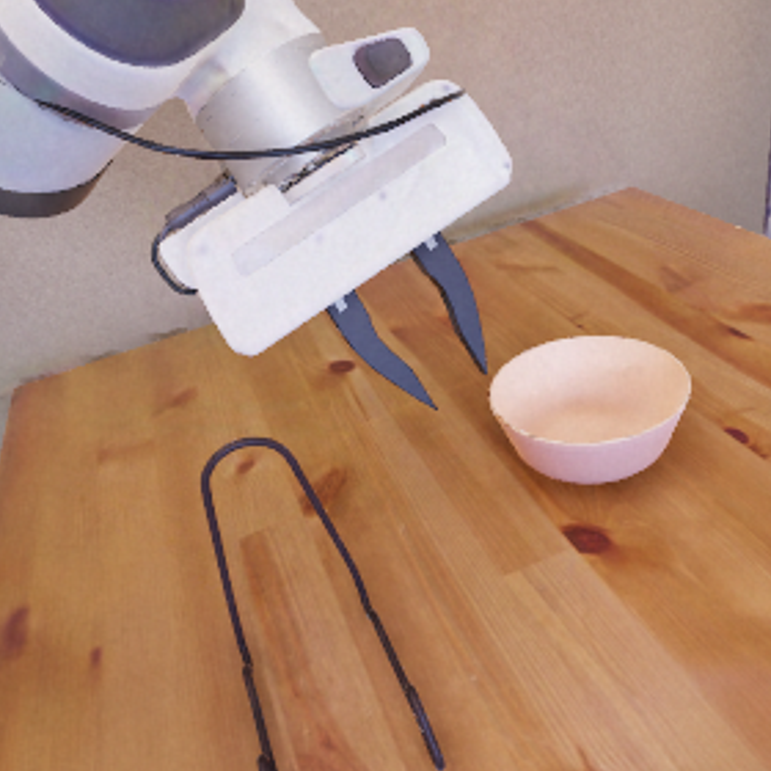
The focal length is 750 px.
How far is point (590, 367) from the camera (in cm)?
54.9
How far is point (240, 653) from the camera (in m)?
0.420
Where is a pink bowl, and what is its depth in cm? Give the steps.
Position in the image: (582, 436)
Edge pixels: (493, 410), (682, 410)
Apparent size = 682 - 493 = 189 px
Actual size ≈ 12.1 cm
Distance = focal length × actual size / apparent size = 750 × 12.1 / 189 = 48.0 cm
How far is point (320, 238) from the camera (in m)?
0.432
